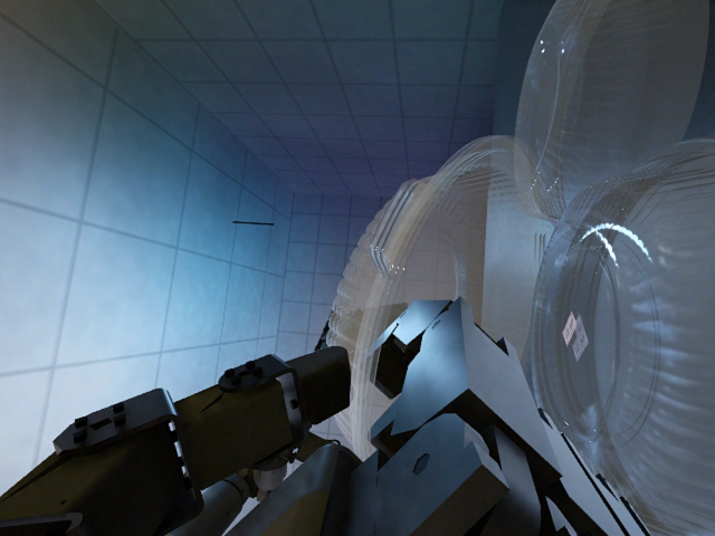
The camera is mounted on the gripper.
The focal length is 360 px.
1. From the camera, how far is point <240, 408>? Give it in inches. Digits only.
5.4
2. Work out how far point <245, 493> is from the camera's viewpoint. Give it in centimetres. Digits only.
76.5
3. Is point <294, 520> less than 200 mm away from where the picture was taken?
yes
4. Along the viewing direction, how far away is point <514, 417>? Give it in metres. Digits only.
0.070
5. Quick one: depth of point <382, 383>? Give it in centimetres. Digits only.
16.5
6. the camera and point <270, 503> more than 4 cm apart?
yes
